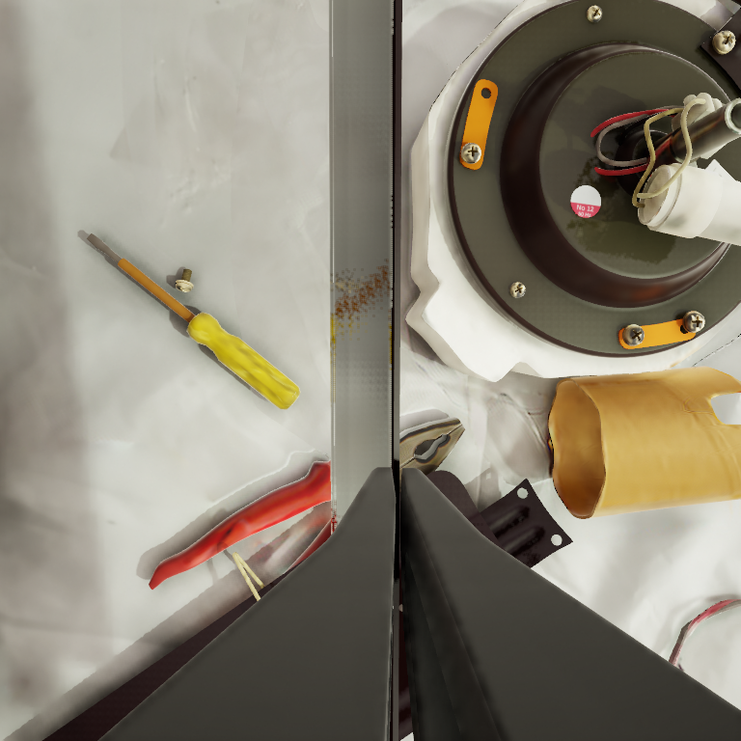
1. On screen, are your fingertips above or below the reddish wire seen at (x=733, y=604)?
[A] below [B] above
[B]
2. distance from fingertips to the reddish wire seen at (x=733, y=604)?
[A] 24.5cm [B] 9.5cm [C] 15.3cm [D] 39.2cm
[D]
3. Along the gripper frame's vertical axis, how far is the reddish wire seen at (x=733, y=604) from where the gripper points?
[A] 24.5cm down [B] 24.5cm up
[A]
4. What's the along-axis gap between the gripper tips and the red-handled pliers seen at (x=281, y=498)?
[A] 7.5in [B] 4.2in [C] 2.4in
[A]
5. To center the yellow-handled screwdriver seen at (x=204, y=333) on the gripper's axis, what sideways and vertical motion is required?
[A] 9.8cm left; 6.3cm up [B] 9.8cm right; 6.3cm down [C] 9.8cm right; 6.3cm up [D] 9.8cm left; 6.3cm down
[D]
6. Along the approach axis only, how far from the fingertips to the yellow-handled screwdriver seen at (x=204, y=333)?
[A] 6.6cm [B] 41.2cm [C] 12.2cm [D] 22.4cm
[D]
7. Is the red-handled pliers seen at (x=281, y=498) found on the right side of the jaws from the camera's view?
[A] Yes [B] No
[B]
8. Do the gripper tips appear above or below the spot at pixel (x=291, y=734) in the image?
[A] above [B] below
[A]
